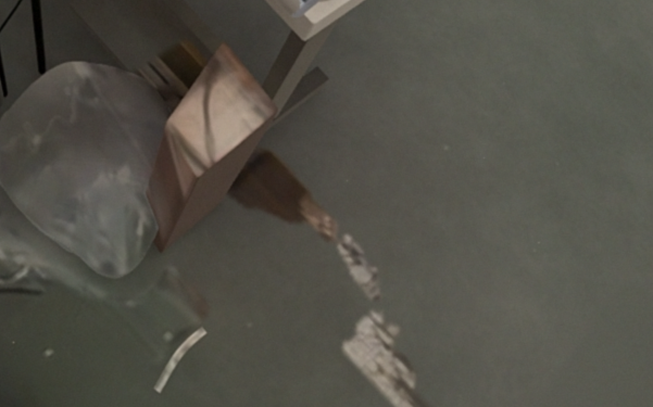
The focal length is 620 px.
How far away does pixel (40, 36) sit from the point where this was shot, in meters? Format: JSON
Answer: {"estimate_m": 1.29}
How far away does pixel (38, 53) sit from the point where this was shot, in meters? Format: JSON
Answer: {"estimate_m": 1.34}
How far away does pixel (77, 231) sit from the point where this was shot, in meters? Format: JSON
Answer: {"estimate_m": 1.21}
How far away does pixel (39, 9) sit from the point where this was shot, in meters? Format: JSON
Answer: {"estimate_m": 1.21}
How far away does pixel (217, 144) sit from the point where this was shot, in meters? Format: JSON
Answer: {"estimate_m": 1.02}
How far away does pixel (85, 206) sit from the point where this was shot, in meters? Format: JSON
Answer: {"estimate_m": 1.20}
Please report the distance between the lens and pixel (125, 247). I need it in meters. Format: JSON
Answer: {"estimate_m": 1.25}
